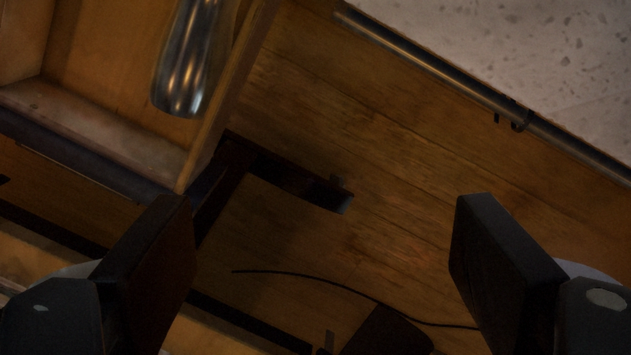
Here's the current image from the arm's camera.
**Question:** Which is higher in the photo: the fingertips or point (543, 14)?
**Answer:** point (543, 14)

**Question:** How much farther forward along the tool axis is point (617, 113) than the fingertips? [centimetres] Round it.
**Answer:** 14

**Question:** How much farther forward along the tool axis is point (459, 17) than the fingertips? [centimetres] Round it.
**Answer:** 15

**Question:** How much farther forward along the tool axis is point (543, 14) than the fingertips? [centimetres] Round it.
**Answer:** 14

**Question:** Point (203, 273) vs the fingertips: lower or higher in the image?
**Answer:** lower

